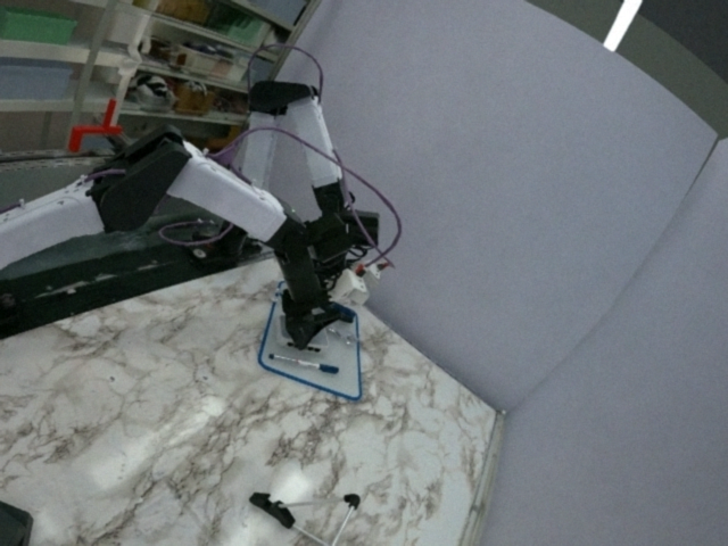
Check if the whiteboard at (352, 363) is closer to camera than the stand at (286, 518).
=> no
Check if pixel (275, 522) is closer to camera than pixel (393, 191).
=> yes
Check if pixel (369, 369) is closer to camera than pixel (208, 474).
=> no
